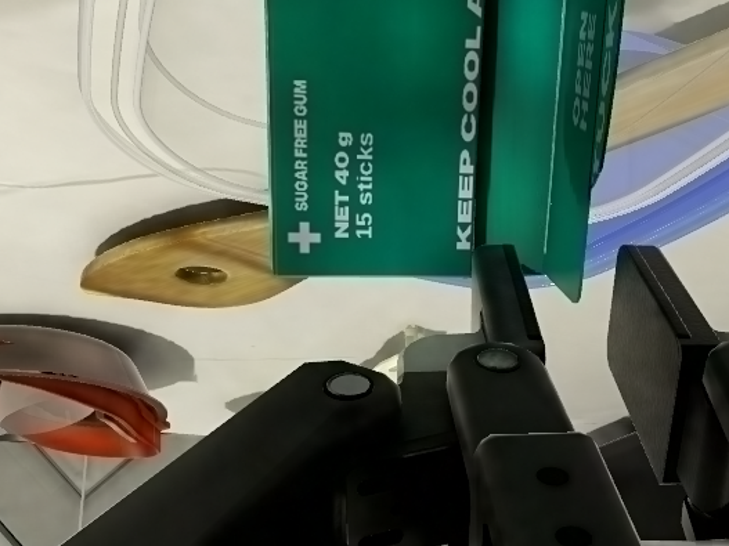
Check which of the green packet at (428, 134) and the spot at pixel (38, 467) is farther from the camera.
The spot at pixel (38, 467)

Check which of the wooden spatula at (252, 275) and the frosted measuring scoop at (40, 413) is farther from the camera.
The frosted measuring scoop

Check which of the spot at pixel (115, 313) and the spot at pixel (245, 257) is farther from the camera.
The spot at pixel (115, 313)

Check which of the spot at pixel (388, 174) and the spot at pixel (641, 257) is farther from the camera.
The spot at pixel (388, 174)

